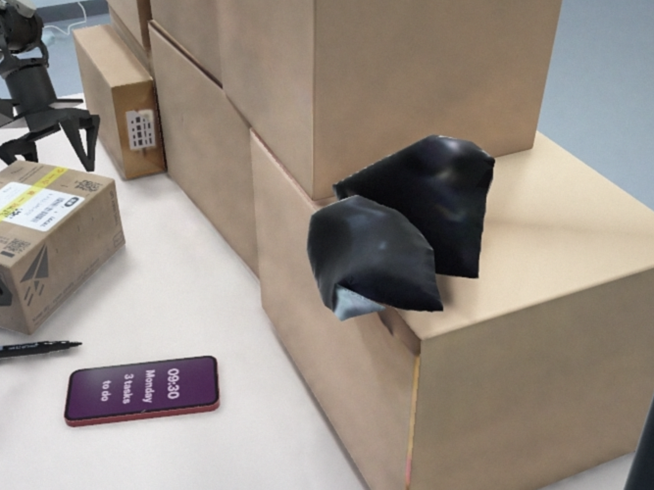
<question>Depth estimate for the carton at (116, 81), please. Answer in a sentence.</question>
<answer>It's about 1123 mm away.</answer>
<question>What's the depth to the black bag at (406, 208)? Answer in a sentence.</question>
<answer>I'd say 617 mm.</answer>
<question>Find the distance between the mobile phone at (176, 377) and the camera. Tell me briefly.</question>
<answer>Somewhere near 851 mm.</answer>
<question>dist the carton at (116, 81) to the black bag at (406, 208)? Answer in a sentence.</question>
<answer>I get 650 mm.</answer>
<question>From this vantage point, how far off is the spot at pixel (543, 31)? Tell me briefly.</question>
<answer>Somewhere near 699 mm.</answer>
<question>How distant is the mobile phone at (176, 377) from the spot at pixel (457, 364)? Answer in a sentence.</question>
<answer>I get 366 mm.</answer>
